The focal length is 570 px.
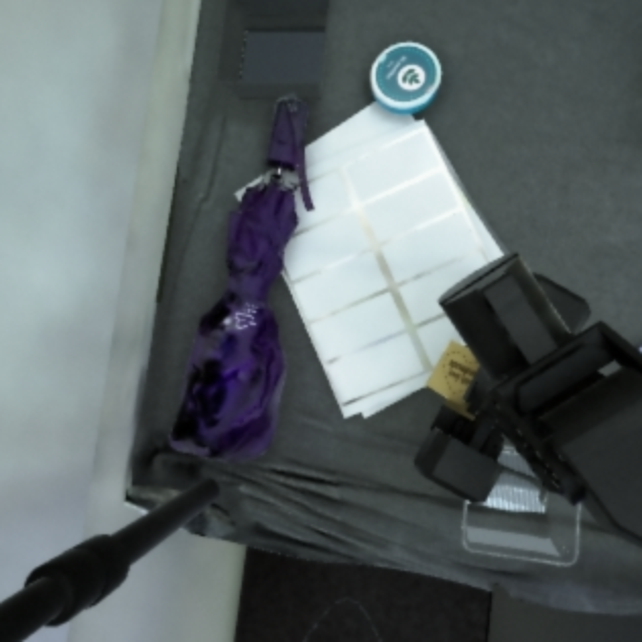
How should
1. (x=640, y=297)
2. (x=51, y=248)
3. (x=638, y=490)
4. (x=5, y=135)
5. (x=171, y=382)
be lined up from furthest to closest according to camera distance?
1. (x=171, y=382)
2. (x=640, y=297)
3. (x=51, y=248)
4. (x=5, y=135)
5. (x=638, y=490)

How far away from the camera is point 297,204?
66.9 centimetres

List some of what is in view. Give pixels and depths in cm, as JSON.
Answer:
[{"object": "clear case", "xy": [559, 549], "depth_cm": 55.1}, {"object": "purple umbrella", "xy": [234, 417], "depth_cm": 56.4}]

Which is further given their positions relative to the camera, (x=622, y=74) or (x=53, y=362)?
(x=622, y=74)

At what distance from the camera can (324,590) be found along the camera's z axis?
132.2 centimetres

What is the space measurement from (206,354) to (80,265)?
0.553ft

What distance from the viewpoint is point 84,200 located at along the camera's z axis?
474mm

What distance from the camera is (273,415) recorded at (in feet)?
2.00

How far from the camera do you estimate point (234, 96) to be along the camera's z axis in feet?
2.29

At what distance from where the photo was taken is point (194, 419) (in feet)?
1.90

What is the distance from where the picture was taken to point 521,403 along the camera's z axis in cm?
33.2

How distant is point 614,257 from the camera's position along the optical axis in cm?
62.0

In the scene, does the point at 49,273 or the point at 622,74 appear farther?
the point at 622,74

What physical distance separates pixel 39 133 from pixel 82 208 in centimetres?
7.6

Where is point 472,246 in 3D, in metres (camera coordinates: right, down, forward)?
(0.163, -0.081, 0.636)

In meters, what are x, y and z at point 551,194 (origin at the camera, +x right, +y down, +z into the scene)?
(0.247, -0.137, 0.636)

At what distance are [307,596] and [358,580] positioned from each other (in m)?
0.13

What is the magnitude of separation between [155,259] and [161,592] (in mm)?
481
